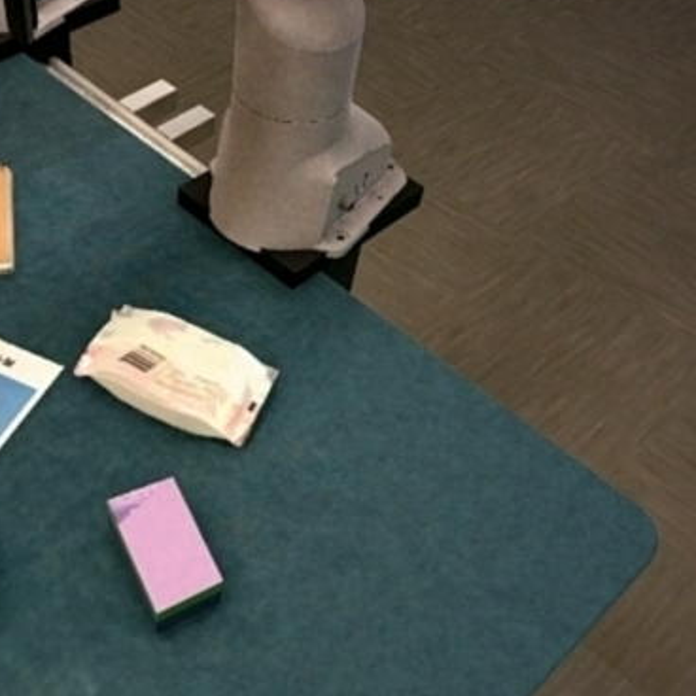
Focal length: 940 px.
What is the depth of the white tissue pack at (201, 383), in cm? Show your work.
True size ~ 16.6 cm
Edge pixels: (96, 335), (259, 410)
Size in pixels = sqrt((259 - 96)**2 + (410 - 335)**2) = 179 px
Distance = focal length * true size / size in pixels = 940 * 16.6 / 179 = 87.2 cm
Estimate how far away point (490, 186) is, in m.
2.227
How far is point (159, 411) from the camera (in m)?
0.822
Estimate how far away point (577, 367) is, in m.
1.913
